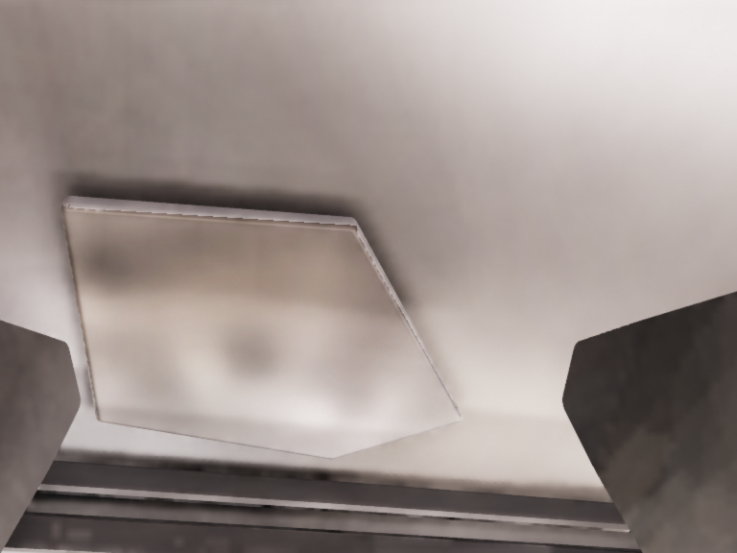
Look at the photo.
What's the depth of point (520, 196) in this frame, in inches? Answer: About 4.3 in.
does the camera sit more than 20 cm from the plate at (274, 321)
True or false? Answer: false
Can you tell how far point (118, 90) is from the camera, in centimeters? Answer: Maybe 9.0 cm.
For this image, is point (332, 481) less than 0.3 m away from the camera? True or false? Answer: true
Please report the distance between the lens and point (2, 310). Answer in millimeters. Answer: 105 mm, roughly.
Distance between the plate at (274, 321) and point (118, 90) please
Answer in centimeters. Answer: 4.4 cm or so.
